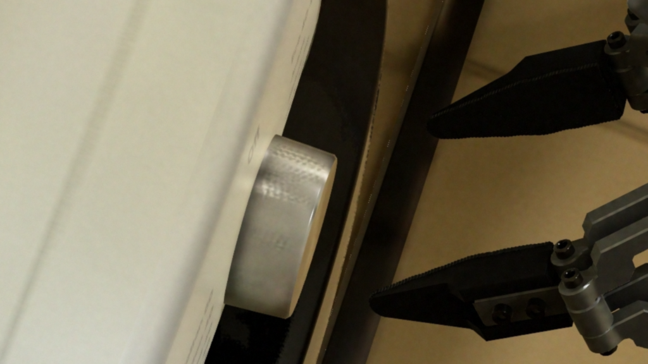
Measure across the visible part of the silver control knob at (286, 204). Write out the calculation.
True size ≈ 5.2 cm
Endpoints: (256, 312), (304, 144)
Apparent size = √((304 - 256)² + (312 - 144)²) = 175 px
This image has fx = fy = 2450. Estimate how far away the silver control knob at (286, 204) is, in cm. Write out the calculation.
Depth = focal length × true size / apparent size = 2450 × 5.2 / 175 = 72.8 cm
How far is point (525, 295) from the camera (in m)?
0.66
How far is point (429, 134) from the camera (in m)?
1.59
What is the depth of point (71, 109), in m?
0.67
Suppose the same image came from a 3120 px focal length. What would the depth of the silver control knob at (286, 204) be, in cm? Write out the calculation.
Depth = focal length × true size / apparent size = 3120 × 5.2 / 175 = 92.7 cm
